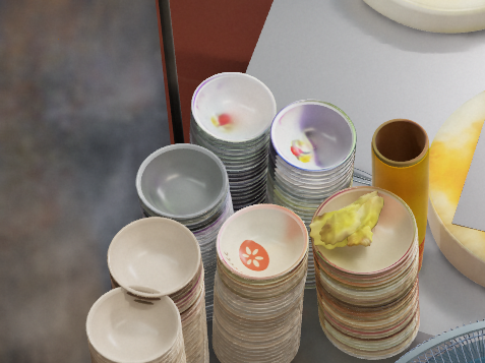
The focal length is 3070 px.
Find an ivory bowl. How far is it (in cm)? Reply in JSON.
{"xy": [278, 232], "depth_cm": 448.1}
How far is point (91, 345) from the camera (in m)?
4.299
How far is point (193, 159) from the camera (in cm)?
447.9
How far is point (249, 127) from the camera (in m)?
4.595
